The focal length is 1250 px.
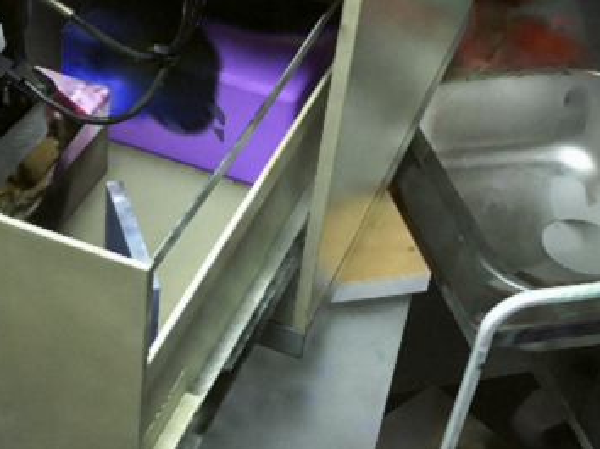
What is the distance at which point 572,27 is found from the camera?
1856 mm

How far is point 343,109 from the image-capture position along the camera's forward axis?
1073 millimetres

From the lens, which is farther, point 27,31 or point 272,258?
point 27,31

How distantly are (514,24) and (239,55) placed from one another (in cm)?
74.4

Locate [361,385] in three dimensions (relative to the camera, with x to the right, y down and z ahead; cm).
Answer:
(7.5, 19.5, 153.1)

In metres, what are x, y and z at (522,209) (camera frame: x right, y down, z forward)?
(0.309, -0.021, 1.756)

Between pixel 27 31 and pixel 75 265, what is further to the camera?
pixel 27 31

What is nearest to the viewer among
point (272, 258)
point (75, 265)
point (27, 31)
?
point (75, 265)

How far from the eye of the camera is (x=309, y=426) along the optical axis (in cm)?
155.5

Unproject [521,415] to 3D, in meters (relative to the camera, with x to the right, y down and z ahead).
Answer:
(0.427, 0.370, 2.458)

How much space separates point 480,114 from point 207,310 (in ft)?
2.94

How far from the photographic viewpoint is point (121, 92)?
1.24 metres

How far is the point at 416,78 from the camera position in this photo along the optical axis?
1455 millimetres

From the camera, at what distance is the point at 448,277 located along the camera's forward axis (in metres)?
1.41

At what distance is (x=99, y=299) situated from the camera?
756 millimetres

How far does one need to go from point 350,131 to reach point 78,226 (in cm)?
27.4

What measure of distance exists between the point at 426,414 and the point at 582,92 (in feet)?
2.16

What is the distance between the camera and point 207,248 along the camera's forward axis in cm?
118.3

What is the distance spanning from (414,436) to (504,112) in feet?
2.05

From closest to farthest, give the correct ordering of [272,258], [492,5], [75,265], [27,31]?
[75,265] < [272,258] < [27,31] < [492,5]

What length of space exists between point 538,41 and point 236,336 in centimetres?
94.6

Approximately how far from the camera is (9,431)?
0.87 meters
